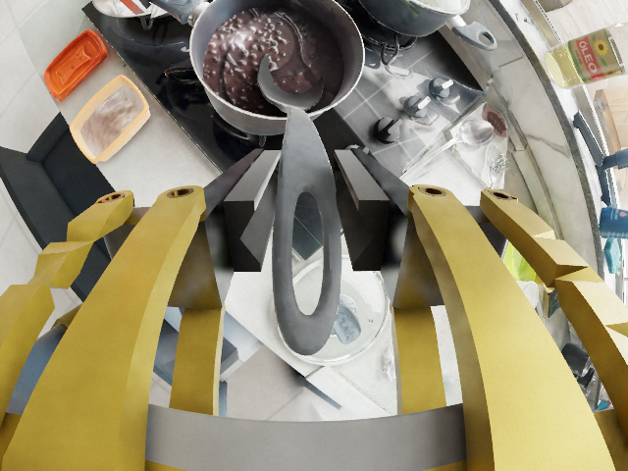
By how much should the gripper move forward to bring its tips level with the orange plastic tub seen at (96,136)? around 7.2 in
By how much should the gripper move forward to bring its tips level with the stove grate seen at (395,52)? around 11.0 in
By how much should the gripper move forward to bring its tips level with the stove dial seen at (438,91)? around 12.6 in
Please say if the stove dial seen at (438,91) is on the left or right of the tool. right
Calculate the gripper-frame translation, excluding approach, that aligns the gripper with the stove grate seen at (395,52). 4.9 in right, 4.4 in up
Which way, and how far, should the hand shift sideways to be centered on the orange plastic tub seen at (96,136)? 11.0 in left
